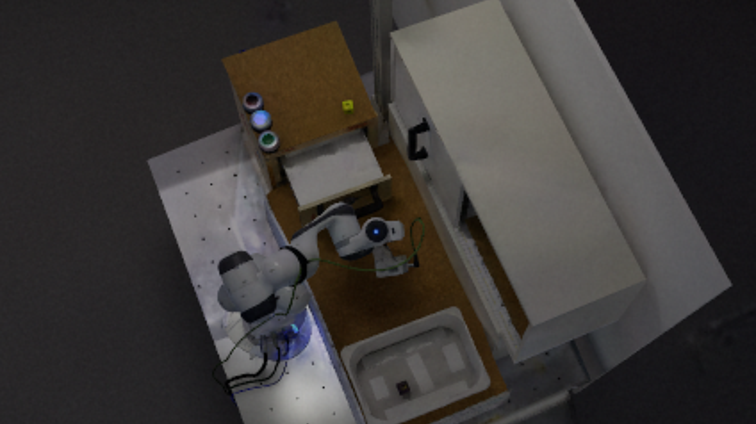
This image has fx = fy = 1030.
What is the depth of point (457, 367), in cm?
339.1
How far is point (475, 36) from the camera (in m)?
3.129
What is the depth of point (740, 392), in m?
4.446
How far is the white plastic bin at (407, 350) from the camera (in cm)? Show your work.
True size ~ 41.3 cm
Edge pixels: (356, 391), (474, 344)
Size in the image = sqrt((474 - 356)**2 + (391 - 344)**2) = 127 px
Distance = focal length * true size / size in the image = 1030 * 41.3 / 127 = 335.0 cm
